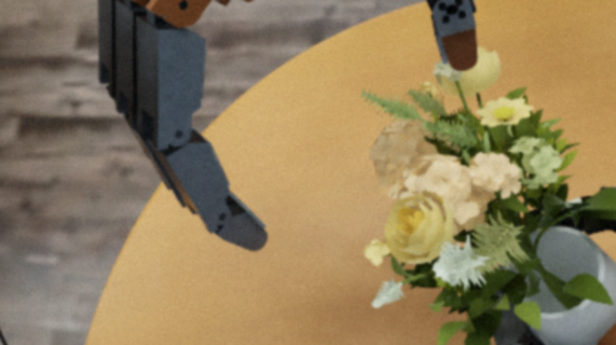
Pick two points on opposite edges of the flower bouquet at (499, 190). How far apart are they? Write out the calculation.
Actual span ≈ 15.7 cm
Opposite edges: (366, 257), (577, 152)
Span in pixels = √((577 − 366)² + (257 − 152)²) = 236 px
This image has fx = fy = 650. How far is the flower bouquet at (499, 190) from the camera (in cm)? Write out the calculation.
Distance from the camera = focal length × actual span / span in pixels = 650 × 15.7 / 236 = 43.2 cm
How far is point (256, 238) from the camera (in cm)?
40.2
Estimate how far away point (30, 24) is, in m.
2.002
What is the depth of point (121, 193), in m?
1.667
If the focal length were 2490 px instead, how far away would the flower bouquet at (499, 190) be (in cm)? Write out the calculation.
Distance from the camera = focal length × actual span / span in pixels = 2490 × 15.7 / 236 = 165.6 cm
